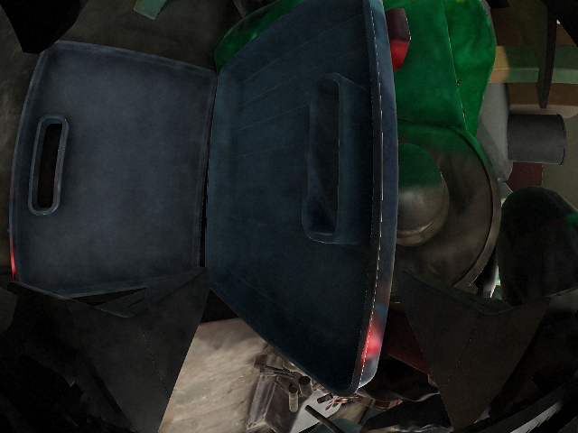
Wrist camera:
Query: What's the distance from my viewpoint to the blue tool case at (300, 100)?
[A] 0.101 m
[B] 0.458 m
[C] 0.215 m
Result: [C]
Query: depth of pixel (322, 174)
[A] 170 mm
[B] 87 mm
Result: [A]
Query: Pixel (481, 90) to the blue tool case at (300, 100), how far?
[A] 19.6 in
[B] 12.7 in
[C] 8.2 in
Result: [B]
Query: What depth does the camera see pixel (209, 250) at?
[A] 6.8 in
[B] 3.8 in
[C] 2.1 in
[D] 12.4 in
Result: [D]
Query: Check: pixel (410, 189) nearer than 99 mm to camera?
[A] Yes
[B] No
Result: [B]
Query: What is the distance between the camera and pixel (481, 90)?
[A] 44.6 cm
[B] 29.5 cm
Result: [B]
